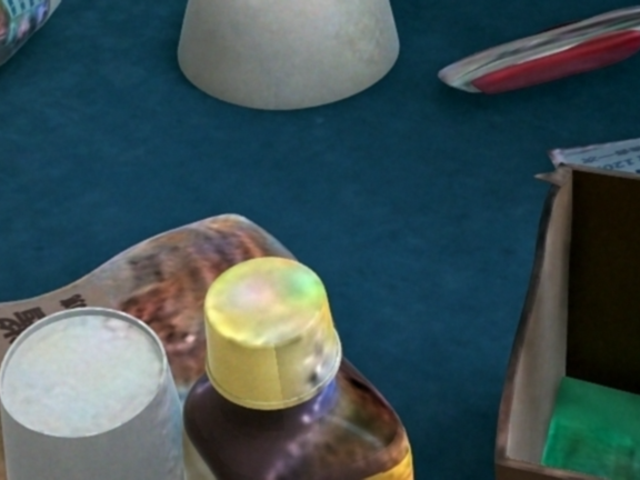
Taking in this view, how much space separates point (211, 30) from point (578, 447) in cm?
32.3

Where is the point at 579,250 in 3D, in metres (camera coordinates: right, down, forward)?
(0.098, 0.004, 0.541)

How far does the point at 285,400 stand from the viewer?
36.3 centimetres

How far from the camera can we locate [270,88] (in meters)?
0.745

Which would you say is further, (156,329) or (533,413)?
(156,329)

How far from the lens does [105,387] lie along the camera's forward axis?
0.466 metres

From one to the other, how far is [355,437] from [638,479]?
0.609 ft

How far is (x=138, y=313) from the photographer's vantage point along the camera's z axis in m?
0.596

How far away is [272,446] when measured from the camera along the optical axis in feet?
1.230

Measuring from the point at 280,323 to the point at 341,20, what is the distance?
41.0cm

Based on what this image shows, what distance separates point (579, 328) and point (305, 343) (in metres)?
0.241

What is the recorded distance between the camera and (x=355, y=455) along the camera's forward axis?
37.9 cm

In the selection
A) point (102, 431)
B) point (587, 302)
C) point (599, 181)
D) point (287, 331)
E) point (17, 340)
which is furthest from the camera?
point (587, 302)

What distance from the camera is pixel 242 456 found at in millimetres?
375

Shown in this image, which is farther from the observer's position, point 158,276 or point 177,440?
point 158,276

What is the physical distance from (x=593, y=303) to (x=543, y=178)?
76 mm

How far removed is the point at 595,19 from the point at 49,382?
433 millimetres

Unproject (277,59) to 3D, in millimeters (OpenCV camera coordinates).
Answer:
(-22, -93, 738)

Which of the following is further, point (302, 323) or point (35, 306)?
point (35, 306)

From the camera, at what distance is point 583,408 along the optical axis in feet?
1.811

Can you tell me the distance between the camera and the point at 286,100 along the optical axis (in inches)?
29.45

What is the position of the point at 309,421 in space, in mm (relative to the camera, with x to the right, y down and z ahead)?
(-3, 48, 377)

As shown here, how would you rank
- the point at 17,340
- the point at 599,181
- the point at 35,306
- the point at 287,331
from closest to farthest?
the point at 287,331 < the point at 17,340 < the point at 599,181 < the point at 35,306
